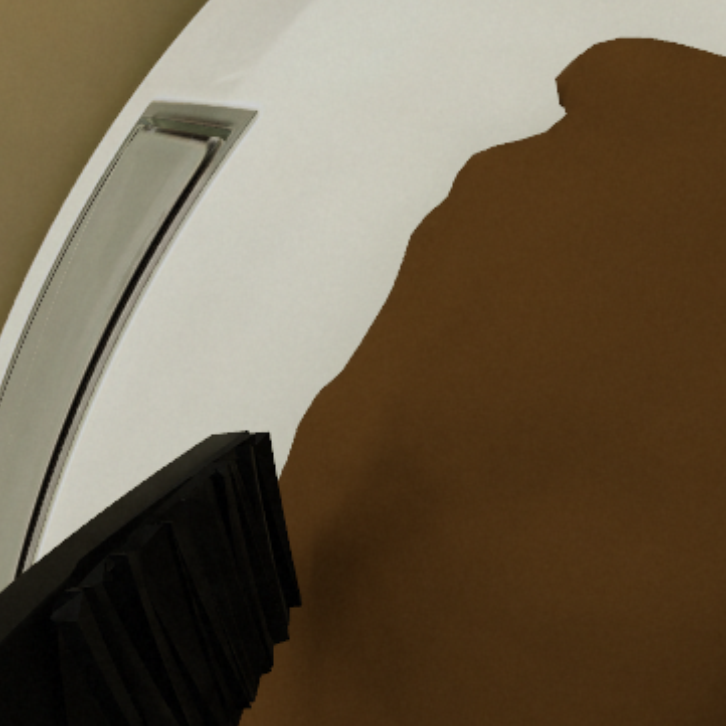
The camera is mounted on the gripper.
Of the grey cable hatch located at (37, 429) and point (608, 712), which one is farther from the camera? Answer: the grey cable hatch located at (37, 429)
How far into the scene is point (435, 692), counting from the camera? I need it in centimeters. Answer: 7.3 cm
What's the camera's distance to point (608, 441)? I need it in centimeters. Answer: 7.9 cm
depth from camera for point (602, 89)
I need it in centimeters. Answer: 10.4 cm
